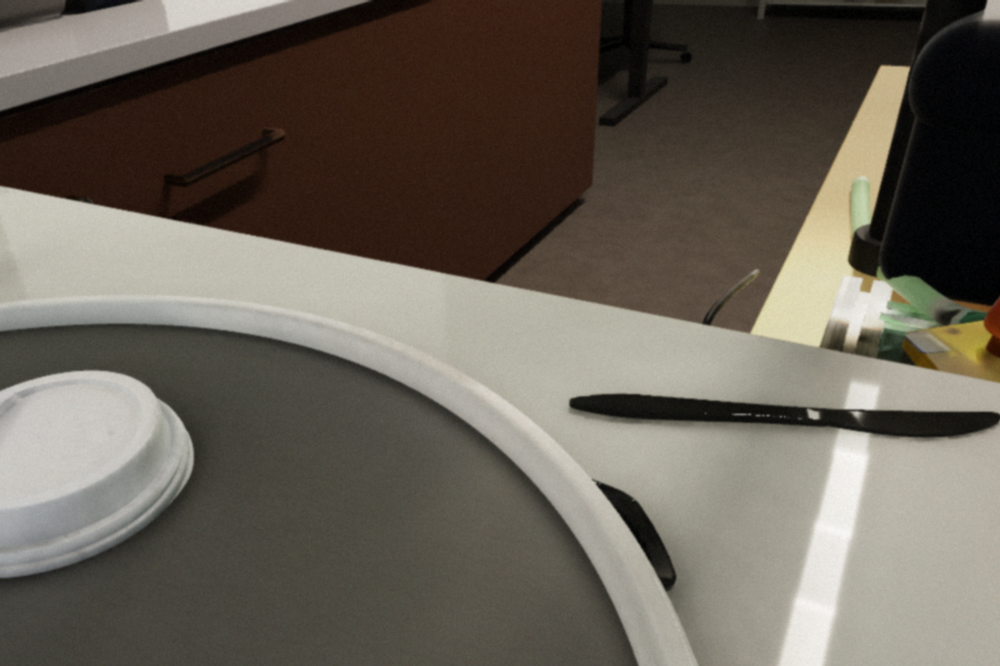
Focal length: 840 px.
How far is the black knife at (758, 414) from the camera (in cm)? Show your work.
Actual size: about 15.7 cm
Edge pixels: (569, 405), (992, 426)
Apparent size = sqrt((992 - 569)^2 + (426 - 405)^2) = 424 px
Distance from the camera = focal length * actual size / apparent size = 840 * 15.7 / 424 = 31.1 cm
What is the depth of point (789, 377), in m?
0.354
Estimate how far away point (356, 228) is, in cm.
170.5
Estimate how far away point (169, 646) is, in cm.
22.4
